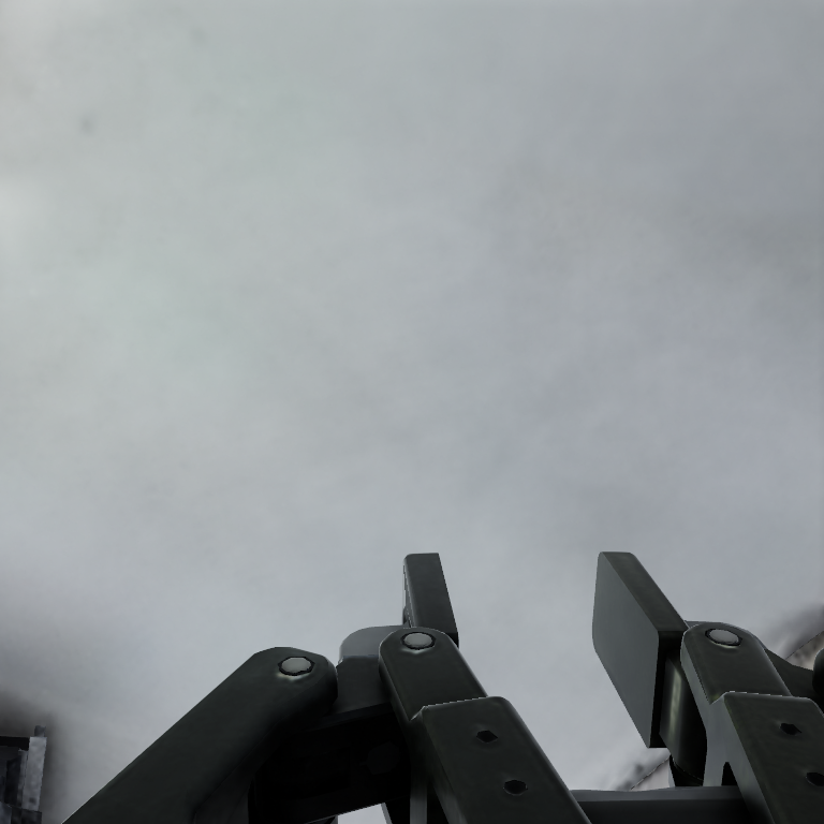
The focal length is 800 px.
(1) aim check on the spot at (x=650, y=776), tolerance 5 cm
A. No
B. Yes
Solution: A
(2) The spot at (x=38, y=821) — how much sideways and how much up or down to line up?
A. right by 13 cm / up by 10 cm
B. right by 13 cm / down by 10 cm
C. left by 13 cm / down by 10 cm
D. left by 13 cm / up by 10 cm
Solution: C
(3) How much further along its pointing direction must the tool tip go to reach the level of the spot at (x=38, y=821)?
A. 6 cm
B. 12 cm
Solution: A
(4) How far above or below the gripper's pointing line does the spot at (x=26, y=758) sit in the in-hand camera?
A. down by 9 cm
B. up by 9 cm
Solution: A
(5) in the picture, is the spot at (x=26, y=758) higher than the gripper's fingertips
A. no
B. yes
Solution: A
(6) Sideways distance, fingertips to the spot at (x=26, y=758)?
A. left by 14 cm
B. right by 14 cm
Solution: A
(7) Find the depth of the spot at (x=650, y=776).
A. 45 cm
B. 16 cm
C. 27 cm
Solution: C
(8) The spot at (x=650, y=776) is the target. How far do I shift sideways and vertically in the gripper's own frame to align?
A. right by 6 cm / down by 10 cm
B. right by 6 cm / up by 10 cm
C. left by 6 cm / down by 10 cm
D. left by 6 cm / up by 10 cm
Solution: A
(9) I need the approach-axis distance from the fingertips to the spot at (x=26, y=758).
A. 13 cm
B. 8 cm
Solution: B
